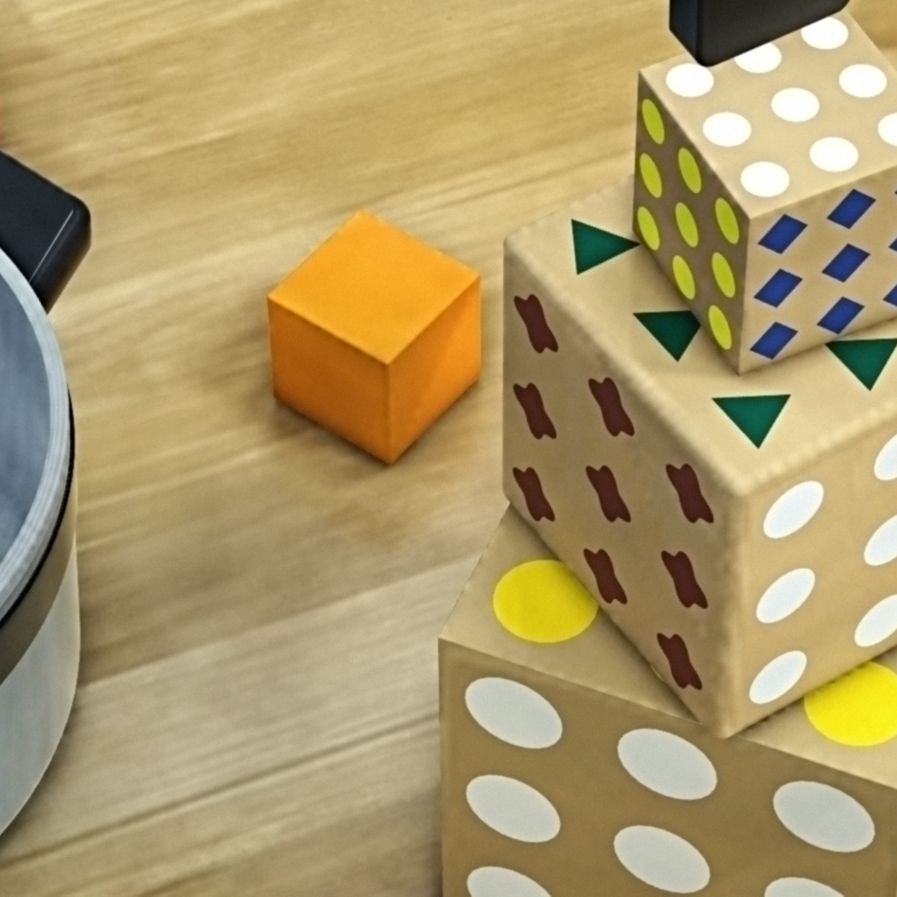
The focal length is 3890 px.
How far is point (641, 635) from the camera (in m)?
0.531
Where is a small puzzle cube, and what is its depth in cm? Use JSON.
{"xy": [769, 247], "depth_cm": 48.1}
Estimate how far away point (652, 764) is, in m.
0.539
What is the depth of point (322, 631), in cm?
62.6
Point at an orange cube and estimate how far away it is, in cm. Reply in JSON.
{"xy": [375, 334], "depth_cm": 63.4}
